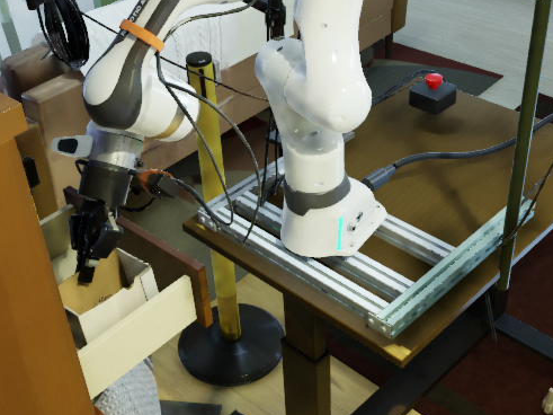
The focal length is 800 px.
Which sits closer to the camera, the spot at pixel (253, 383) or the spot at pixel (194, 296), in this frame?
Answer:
It's the spot at pixel (194, 296).
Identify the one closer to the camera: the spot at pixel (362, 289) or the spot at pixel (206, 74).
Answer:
The spot at pixel (362, 289).
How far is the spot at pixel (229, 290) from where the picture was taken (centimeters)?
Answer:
It's roughly 240 cm from the lens.
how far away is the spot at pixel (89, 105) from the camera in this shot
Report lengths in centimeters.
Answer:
It's roughly 109 cm from the lens.
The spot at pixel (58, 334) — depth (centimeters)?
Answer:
About 104 cm from the camera.
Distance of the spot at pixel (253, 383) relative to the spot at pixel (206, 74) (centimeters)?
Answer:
Just about 100 cm.
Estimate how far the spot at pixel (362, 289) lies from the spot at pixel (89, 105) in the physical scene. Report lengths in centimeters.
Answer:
About 64 cm, straight-line.
